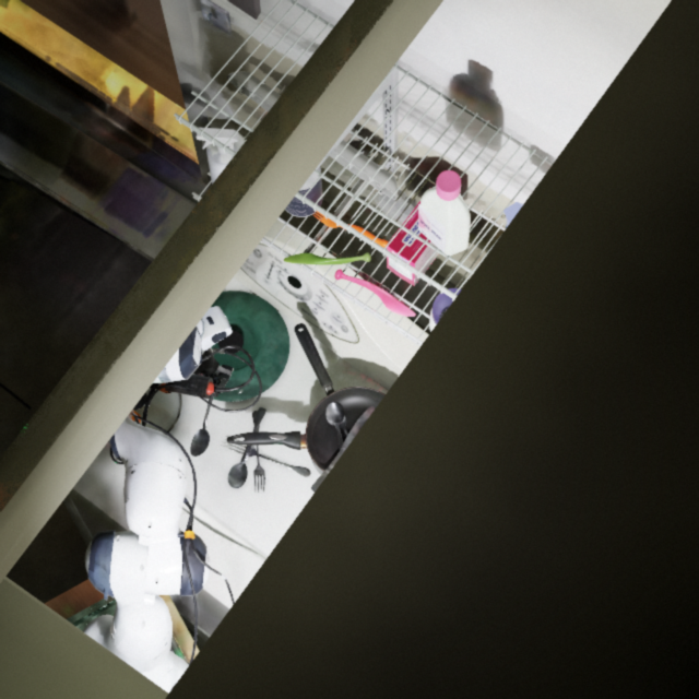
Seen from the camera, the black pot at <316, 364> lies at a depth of 4.20 m.
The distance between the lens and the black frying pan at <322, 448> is 4.16 m.
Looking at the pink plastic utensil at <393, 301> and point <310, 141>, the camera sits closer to point <310, 141>.
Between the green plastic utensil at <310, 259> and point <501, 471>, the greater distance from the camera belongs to the green plastic utensil at <310, 259>.
